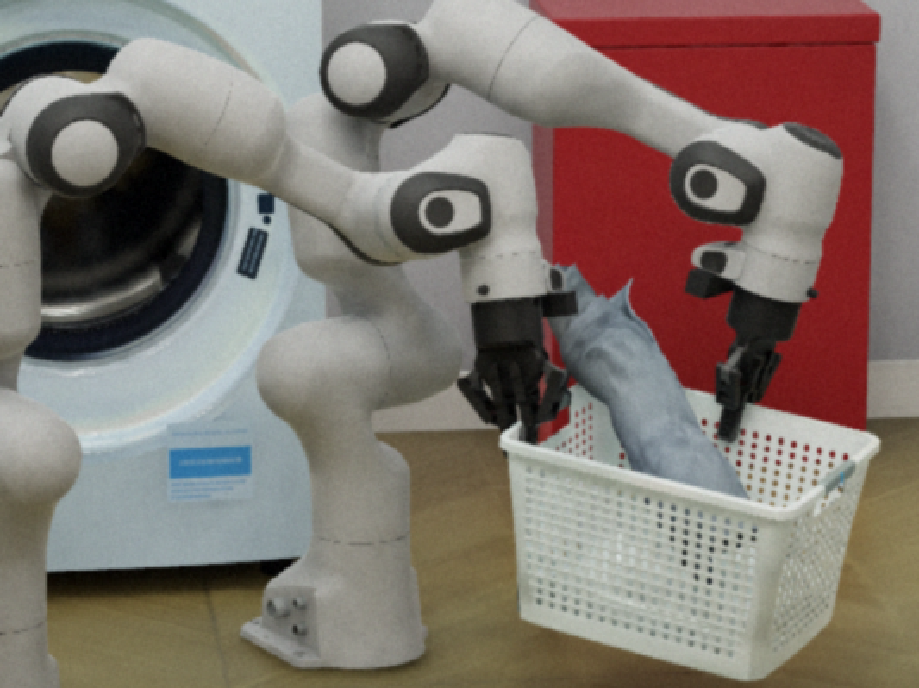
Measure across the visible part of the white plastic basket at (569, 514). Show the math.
True span ≈ 36.5 cm
Edge pixels: (510, 483), (841, 565)
Apparent span = √((841 − 510)² + (565 − 483)²) = 341 px
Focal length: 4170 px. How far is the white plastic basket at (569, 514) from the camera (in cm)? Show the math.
Distance = focal length × true span / apparent span = 4170 × 36.5 / 341 = 446.3 cm
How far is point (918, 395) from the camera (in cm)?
573.8
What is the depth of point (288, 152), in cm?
438.9
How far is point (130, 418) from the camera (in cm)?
488.1
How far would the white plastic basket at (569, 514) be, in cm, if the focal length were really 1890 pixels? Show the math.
Distance = focal length × true span / apparent span = 1890 × 36.5 / 341 = 202.3 cm
